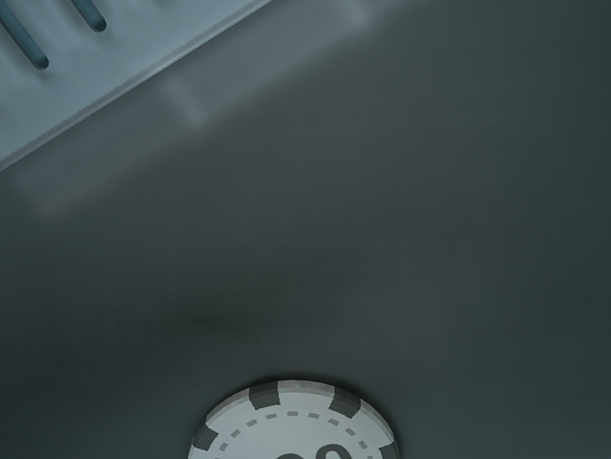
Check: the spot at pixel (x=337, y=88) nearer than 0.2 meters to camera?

Yes

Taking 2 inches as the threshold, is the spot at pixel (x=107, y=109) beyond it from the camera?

Yes

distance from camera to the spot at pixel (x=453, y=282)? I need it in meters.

Roughly 0.134 meters

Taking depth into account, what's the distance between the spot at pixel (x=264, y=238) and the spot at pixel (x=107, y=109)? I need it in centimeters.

Roughly 3.2 centimeters

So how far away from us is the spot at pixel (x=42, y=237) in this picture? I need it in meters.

Roughly 0.130 meters

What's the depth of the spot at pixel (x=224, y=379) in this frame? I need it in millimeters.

Roughly 143 millimeters

